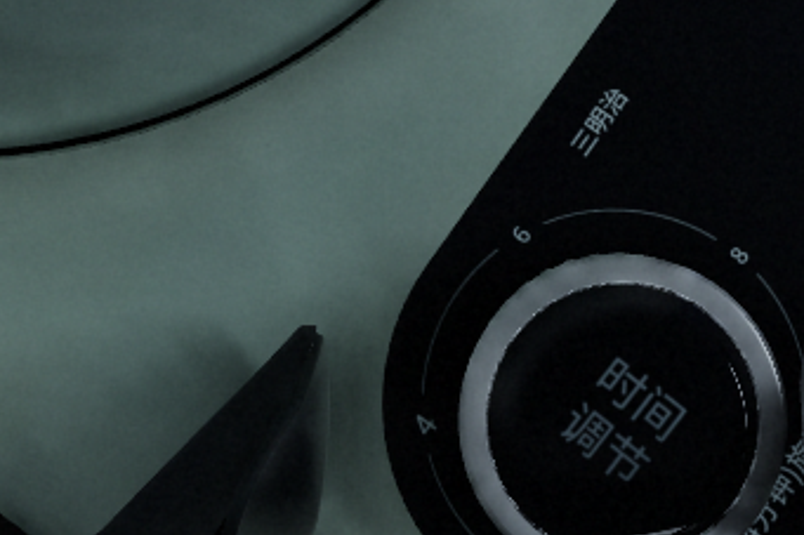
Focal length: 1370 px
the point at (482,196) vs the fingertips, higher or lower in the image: Higher.
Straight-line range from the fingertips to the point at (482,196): 2.3 cm.
